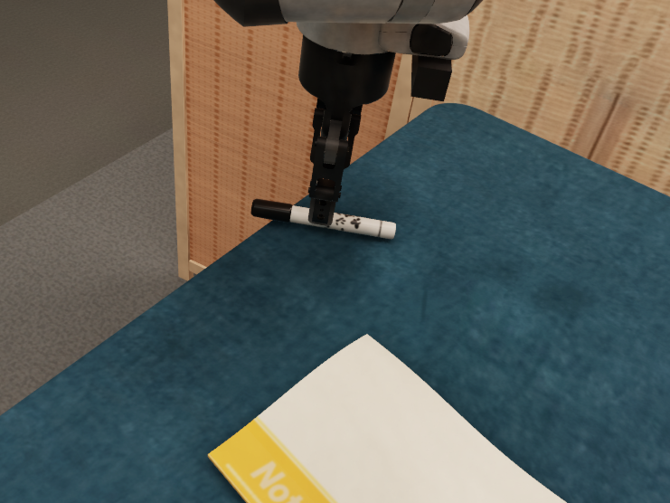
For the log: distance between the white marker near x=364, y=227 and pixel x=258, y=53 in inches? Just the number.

21.9

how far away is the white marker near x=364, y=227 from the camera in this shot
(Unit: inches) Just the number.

26.4

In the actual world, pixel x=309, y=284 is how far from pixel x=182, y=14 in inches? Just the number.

27.5

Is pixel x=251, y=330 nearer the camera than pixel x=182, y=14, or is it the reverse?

pixel x=251, y=330

